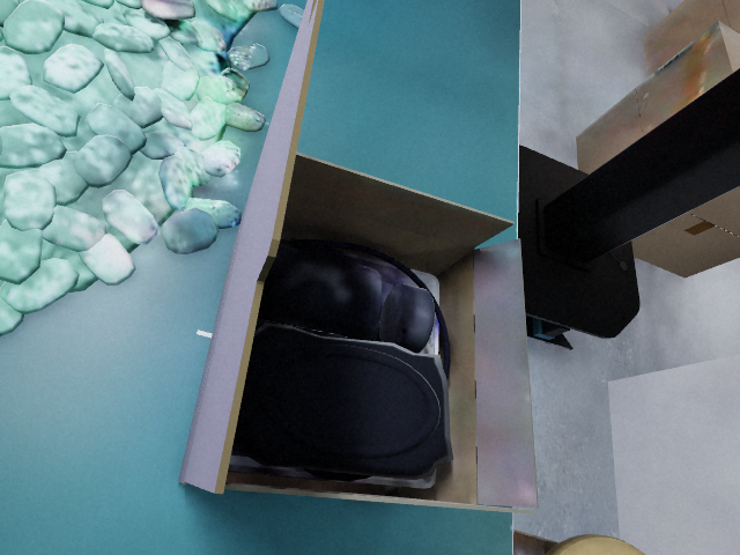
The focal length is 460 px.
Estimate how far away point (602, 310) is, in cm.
119.7
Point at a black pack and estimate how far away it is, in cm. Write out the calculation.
Pixel: (301, 400)
Endpoints: (339, 472), (361, 340)
Size in pixels = √((361 − 339)² + (472 − 340)²) = 134 px
Actual size ≈ 7.8 cm
Distance = focal length × actual size ÷ size in pixels = 460 × 7.8 ÷ 134 = 26.8 cm
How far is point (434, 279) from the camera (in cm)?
37.6
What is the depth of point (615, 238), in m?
1.101
